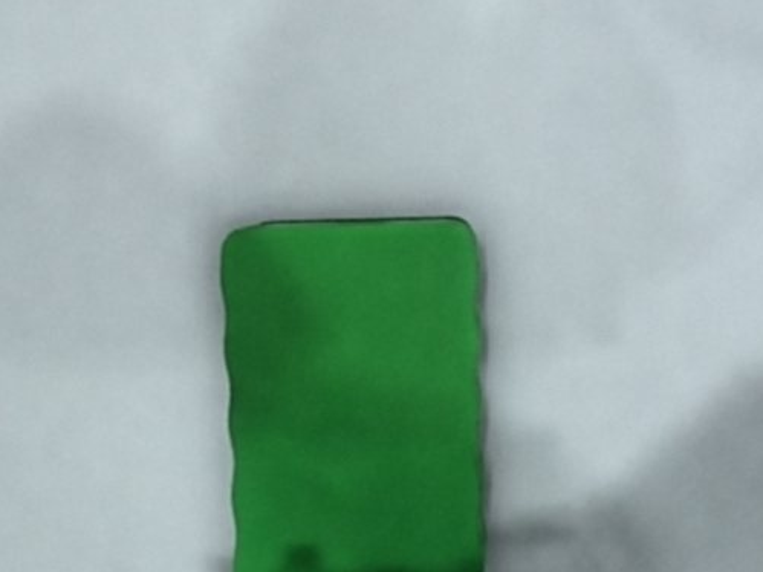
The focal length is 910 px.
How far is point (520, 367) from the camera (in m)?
0.218
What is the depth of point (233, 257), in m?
0.197
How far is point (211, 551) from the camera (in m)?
0.220
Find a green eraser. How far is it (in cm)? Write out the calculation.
Location: (369, 470)
Endpoints: (232, 456), (481, 449)
Span in pixels = √((481 − 232)² + (456 − 449)²) = 249 px
True span ≈ 5.4 cm
Depth = focal length × true span ÷ span in pixels = 910 × 5.4 ÷ 249 = 19.7 cm
